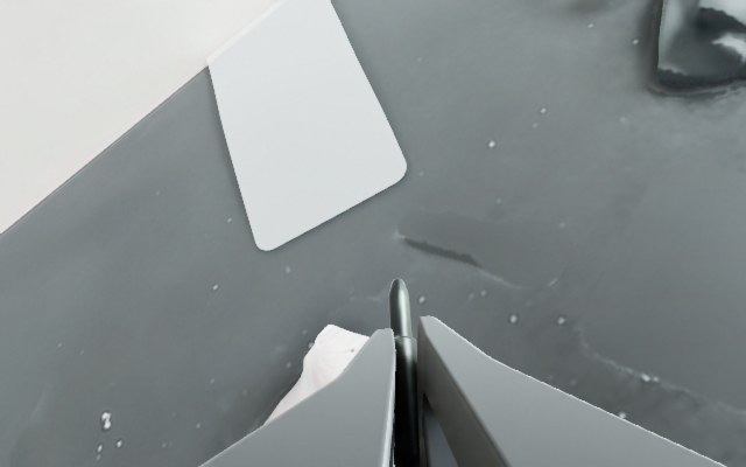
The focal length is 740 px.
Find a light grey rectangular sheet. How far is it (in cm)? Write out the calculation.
Position in the image: (317, 119)
Endpoints: (228, 147), (368, 80)
Apparent size = √((368 − 228)² + (147 − 80)²) = 155 px
True size ≈ 7.3 cm
Depth = focal length × true size ÷ apparent size = 740 × 7.3 ÷ 155 = 34.9 cm
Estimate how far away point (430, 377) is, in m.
0.11
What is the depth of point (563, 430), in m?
0.07
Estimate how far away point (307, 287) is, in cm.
28.9
